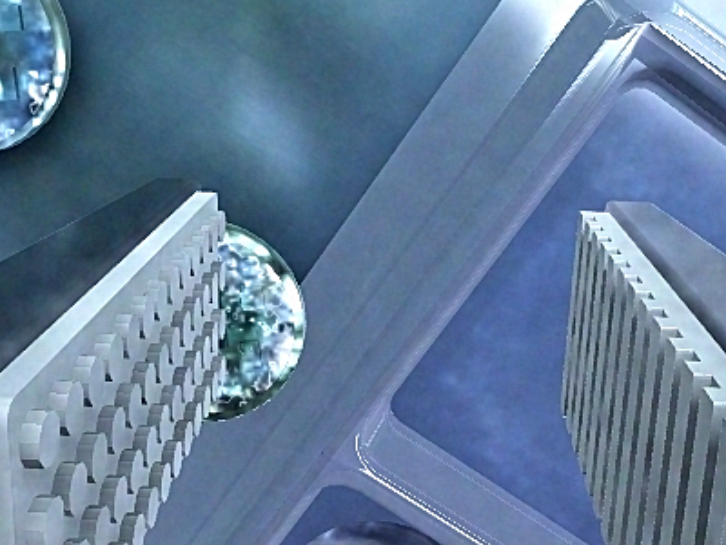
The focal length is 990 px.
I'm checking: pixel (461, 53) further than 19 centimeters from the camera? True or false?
False
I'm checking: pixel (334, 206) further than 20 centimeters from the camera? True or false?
False
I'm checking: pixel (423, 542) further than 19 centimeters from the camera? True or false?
False
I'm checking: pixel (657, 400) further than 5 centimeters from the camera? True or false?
True
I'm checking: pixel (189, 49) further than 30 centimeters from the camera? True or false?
False
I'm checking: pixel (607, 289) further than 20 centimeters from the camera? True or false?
False
